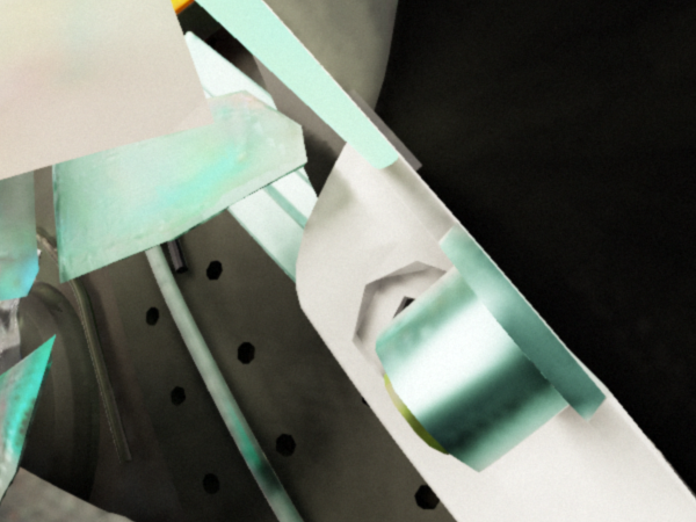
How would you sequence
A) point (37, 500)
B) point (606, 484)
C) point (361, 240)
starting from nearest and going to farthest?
point (606, 484)
point (361, 240)
point (37, 500)

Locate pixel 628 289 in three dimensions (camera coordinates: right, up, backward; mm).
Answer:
(35, -4, -65)

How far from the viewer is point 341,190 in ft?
0.269

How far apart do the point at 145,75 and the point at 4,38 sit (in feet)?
0.047

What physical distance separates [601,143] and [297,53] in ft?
0.149

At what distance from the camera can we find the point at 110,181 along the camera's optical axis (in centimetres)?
8.5

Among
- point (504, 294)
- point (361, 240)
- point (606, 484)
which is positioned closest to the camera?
point (504, 294)

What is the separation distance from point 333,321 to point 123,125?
0.050 metres

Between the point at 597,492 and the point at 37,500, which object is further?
the point at 37,500

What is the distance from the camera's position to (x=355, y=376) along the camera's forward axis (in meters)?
0.074

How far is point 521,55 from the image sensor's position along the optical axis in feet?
0.259

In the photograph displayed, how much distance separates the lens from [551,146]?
7.4 cm

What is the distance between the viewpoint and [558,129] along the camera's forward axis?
7.4 centimetres

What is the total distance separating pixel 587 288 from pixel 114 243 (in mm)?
68

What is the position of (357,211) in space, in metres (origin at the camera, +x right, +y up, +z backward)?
(0.001, 0.007, -0.080)

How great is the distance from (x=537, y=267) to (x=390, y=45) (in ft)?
0.150

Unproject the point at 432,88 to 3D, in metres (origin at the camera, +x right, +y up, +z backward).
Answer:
(0.013, 0.027, -0.084)

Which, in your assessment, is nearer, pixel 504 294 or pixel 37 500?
pixel 504 294

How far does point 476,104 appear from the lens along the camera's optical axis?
80 mm

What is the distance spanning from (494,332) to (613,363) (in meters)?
0.039

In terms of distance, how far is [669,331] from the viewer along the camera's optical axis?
6.1 centimetres

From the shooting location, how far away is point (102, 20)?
3.9 cm
